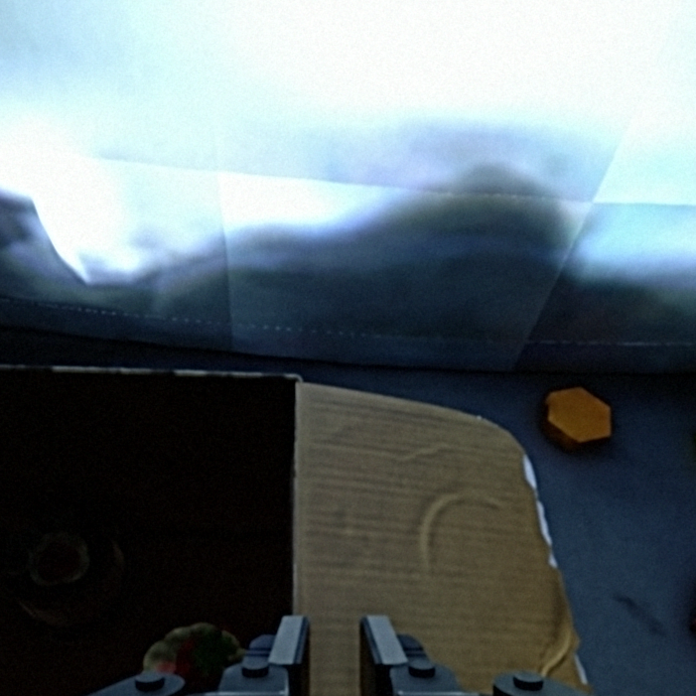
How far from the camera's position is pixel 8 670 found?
30.0 centimetres

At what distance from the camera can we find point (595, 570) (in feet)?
1.262

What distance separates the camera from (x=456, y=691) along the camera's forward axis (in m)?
0.097

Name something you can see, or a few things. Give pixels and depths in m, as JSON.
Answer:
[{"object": "chocolate cake", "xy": [63, 597], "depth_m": 0.291}, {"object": "hexagon", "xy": [575, 425], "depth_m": 0.444}]

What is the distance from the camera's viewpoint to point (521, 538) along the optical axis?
234 millimetres

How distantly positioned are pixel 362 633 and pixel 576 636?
11.6 centimetres

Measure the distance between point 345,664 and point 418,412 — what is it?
11.2cm

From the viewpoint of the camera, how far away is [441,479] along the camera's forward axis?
0.240 metres

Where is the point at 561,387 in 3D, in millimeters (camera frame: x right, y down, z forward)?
(169, 36, 486)

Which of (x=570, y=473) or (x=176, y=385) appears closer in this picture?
(x=176, y=385)

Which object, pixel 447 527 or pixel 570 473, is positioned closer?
pixel 447 527

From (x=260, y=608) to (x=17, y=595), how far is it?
0.434ft

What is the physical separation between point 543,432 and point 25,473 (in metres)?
0.351

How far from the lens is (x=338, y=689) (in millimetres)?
174

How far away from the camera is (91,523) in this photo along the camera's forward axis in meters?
0.316

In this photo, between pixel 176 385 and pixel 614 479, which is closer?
pixel 176 385

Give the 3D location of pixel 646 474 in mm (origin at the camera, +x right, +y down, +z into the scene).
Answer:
(219, 96, 440)

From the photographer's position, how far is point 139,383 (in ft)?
0.821
